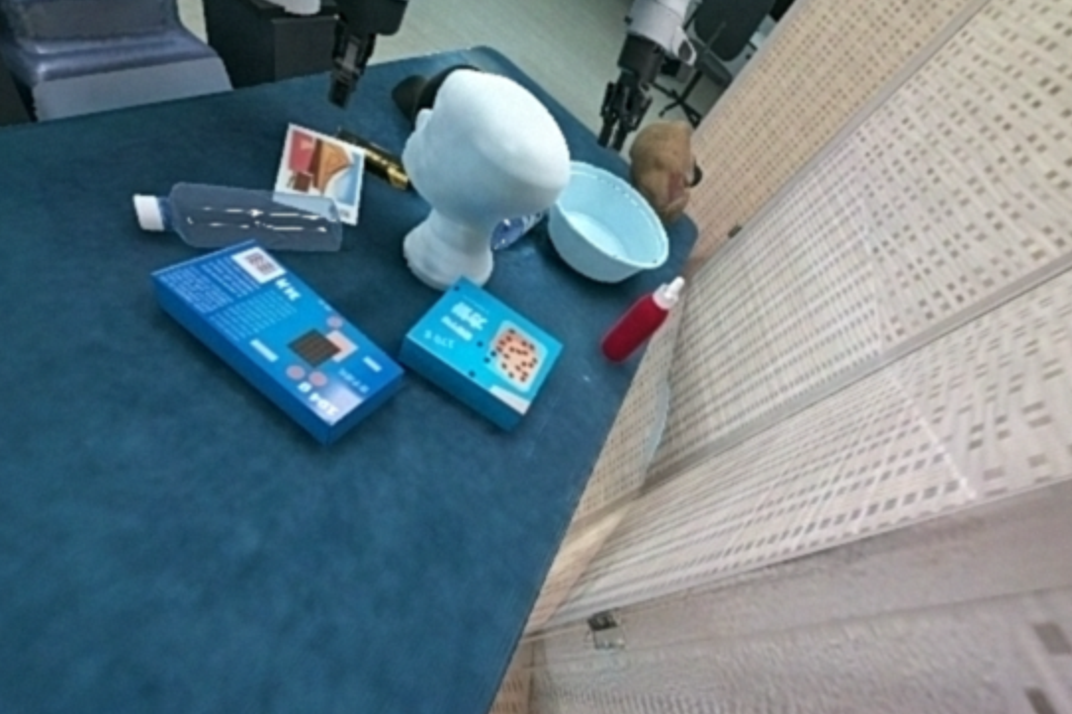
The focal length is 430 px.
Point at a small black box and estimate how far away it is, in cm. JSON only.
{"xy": [394, 173], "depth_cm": 66.5}
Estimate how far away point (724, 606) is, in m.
0.292
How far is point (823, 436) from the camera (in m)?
0.478
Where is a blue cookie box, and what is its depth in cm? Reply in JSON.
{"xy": [283, 331], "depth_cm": 43.4}
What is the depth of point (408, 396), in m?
0.521
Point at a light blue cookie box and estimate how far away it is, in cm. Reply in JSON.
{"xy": [507, 357], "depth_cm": 56.0}
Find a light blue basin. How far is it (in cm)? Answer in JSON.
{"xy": [600, 216], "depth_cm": 91.2}
